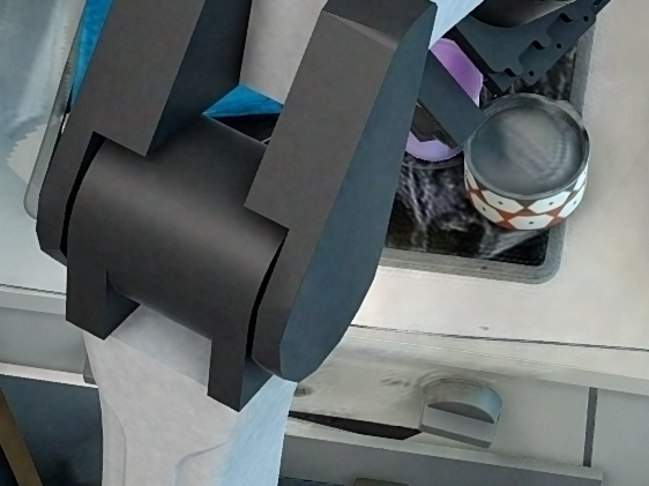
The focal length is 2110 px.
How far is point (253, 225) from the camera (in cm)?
62.4
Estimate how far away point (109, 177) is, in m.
0.636
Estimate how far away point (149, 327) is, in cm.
67.3
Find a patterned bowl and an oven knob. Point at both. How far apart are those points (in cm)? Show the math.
Patterned bowl: at (509, 217), depth: about 106.1 cm
Oven knob: at (445, 413), depth: about 108.3 cm
Gap in the image plane: about 10.6 cm
Depth gap = 108.3 - 106.1 = 2.2 cm
Distance = sqrt(gap in the image plane^2 + depth gap^2) = sqrt(10.6^2 + 2.2^2) = 10.8 cm
